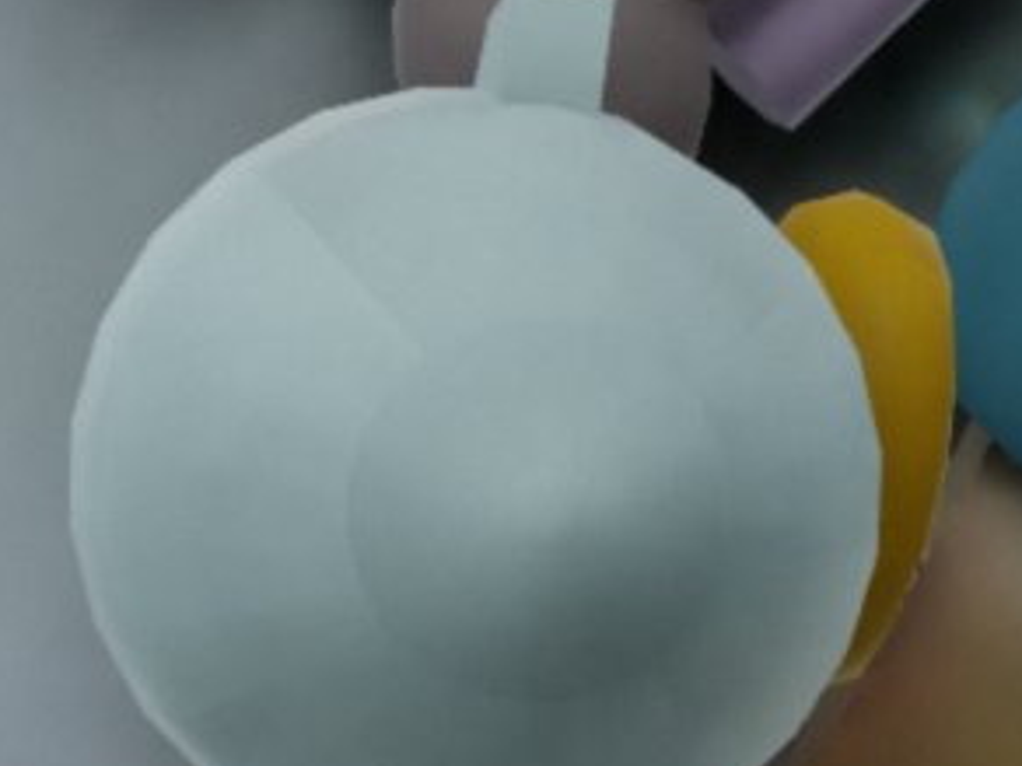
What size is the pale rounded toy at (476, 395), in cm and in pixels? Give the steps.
True size ≈ 3.1 cm
Edges: (271, 140), (769, 758)
Size in the image = √((769 - 271)² + (758 - 140)²) = 794 px
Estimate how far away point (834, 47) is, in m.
0.12
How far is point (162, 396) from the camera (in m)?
0.07
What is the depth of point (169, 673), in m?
0.07
